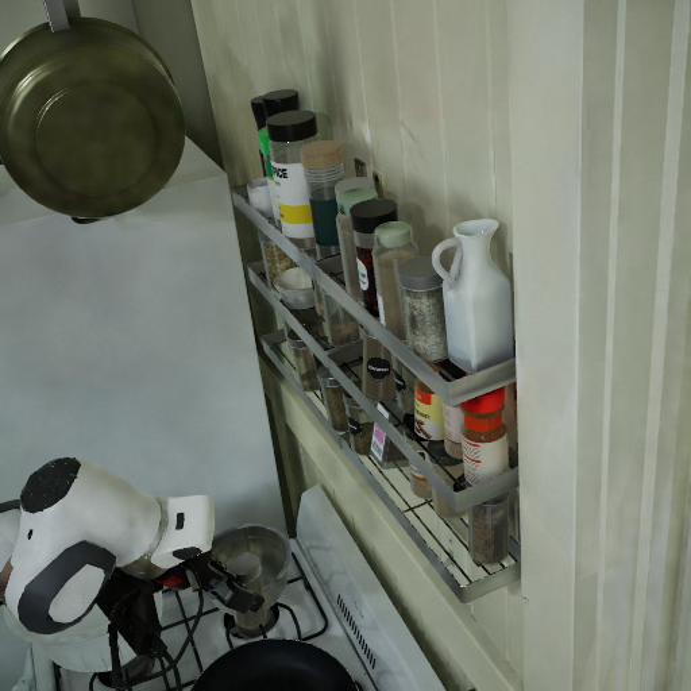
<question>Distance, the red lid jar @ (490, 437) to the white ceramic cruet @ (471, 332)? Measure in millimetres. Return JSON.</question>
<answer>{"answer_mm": 118}</answer>
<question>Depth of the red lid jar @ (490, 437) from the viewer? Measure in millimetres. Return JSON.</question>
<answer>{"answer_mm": 835}</answer>
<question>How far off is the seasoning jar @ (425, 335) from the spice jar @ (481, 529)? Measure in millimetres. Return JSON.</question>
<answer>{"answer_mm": 237}</answer>
